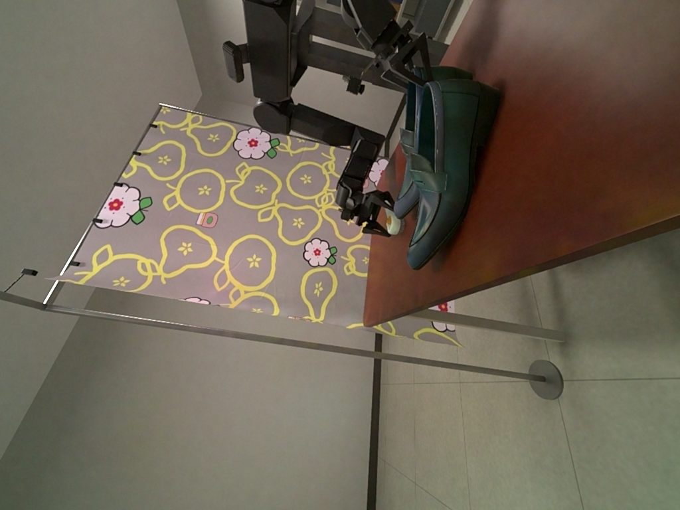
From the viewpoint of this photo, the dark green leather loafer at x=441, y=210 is 43 cm away.
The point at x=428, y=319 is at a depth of 92 cm.
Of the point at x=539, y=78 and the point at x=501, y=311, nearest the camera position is the point at x=539, y=78.
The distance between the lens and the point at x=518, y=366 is 116 cm.
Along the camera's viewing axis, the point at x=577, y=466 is 87 cm out.
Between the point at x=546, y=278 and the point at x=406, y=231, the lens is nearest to the point at x=406, y=231.
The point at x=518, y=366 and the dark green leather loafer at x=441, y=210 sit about 110 cm from each other.
